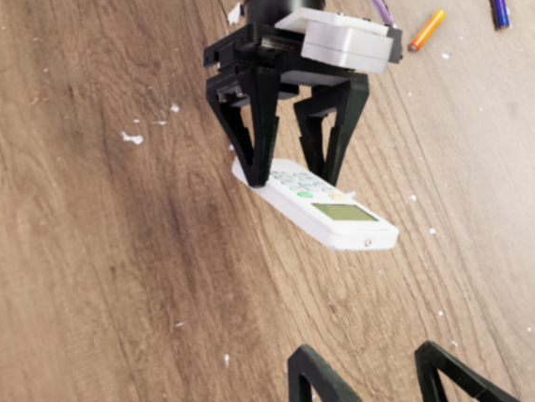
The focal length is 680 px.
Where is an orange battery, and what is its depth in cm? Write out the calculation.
Location: (416, 42)
Endpoints: (412, 48), (442, 11)
Size in pixels = sqrt((442 - 412)**2 + (48 - 11)**2) = 48 px
Physical size ~ 4.5 cm
Depth = focal length * physical size / size in pixels = 680 * 4.5 / 48 = 63.8 cm
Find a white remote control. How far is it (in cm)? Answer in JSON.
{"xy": [307, 201], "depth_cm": 43.1}
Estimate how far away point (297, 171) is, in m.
0.49
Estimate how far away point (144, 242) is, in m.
0.59
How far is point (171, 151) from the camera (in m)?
0.61
